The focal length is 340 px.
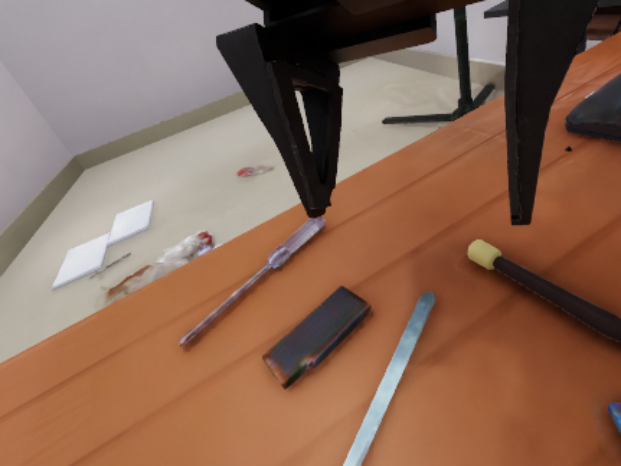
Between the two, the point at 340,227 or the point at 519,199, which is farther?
the point at 340,227

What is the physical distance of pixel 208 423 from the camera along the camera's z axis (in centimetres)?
18.8

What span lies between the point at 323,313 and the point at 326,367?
0.090 feet

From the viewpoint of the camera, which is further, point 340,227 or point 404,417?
point 340,227

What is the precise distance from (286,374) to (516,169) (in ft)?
0.471

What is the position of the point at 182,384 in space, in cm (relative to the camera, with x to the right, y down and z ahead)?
(-7.1, 7.9, 20.8)

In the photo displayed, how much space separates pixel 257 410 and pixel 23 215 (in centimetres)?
192.1

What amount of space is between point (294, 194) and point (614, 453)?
107.6cm

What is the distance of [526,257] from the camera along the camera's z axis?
193mm

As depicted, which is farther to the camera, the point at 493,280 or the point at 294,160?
the point at 493,280

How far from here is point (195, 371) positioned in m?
0.212

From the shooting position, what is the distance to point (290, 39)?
0.127 m

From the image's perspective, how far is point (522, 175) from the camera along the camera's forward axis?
0.319 ft

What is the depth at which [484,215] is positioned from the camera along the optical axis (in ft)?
0.737

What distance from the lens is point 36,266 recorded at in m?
1.366

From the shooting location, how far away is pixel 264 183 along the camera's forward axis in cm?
129.4

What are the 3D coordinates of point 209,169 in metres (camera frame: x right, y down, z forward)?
(-0.479, -0.322, 1.567)
